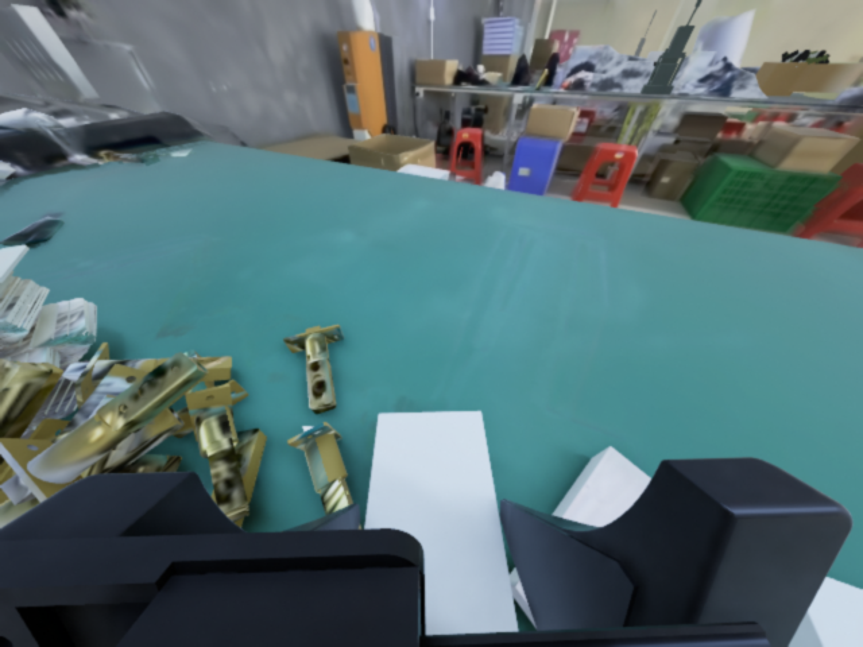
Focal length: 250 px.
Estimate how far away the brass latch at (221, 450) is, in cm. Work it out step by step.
Real size ≈ 9.1 cm
Opposite edges: (206, 388), (239, 518)
Apparent size = √((239 − 206)² + (518 − 388)²) = 134 px
Depth = focal length × real size / apparent size = 250 × 9.1 / 134 = 17.0 cm
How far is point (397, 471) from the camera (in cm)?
14.7
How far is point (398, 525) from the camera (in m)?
0.130
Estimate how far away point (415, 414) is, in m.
0.171
